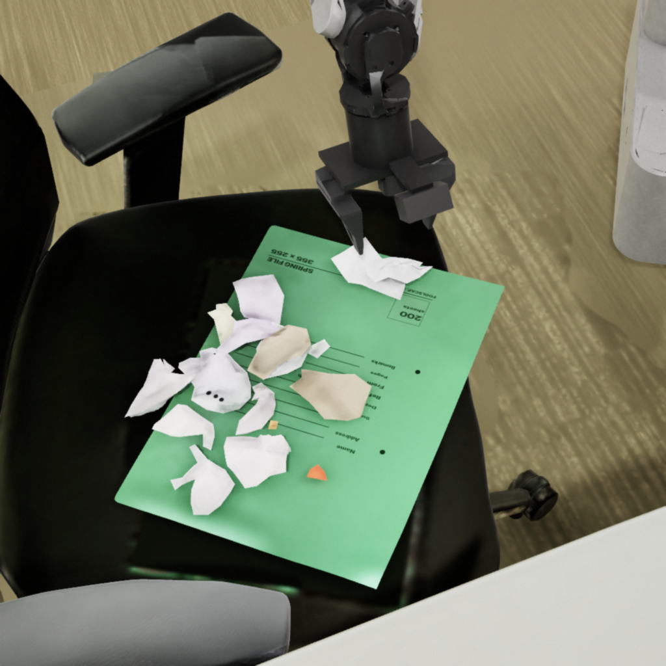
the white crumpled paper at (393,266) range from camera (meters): 1.087
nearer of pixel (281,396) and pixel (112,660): pixel (112,660)
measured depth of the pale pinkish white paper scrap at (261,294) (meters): 1.094
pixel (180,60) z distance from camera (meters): 1.112
